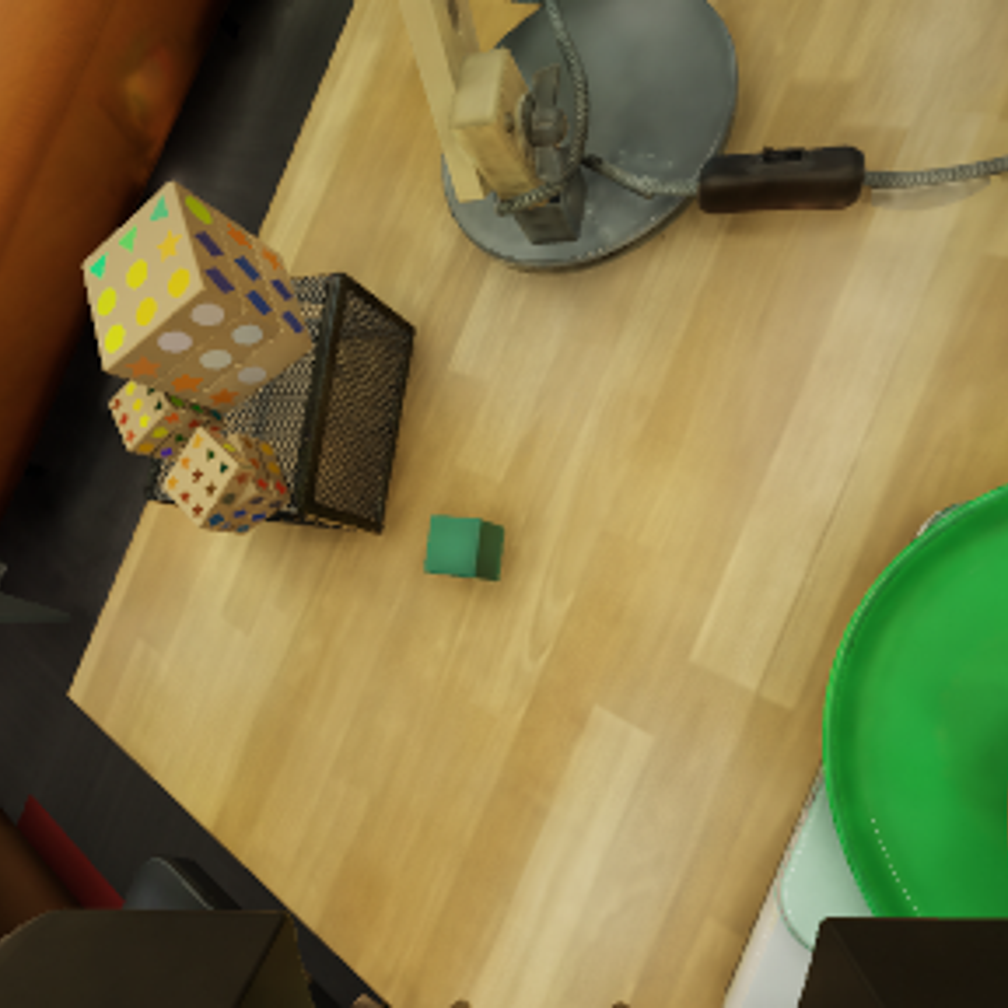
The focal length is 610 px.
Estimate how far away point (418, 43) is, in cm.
20.8
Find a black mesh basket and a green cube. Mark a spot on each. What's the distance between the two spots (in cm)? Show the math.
Black mesh basket: pixel (337, 411), depth ~ 27.3 cm
Green cube: pixel (453, 537), depth ~ 26.3 cm
Difference in the image plane ~ 7.7 cm
Depth difference = 27.3 - 26.3 = 1.0 cm
Total distance = sqrt(difference in the image plane**2 + depth difference**2) = sqrt(7.7**2 + 1.0**2) = 7.8 cm
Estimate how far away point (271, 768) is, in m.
0.313
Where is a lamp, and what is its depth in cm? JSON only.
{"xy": [554, 173], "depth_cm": 22.8}
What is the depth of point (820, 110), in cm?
25.4
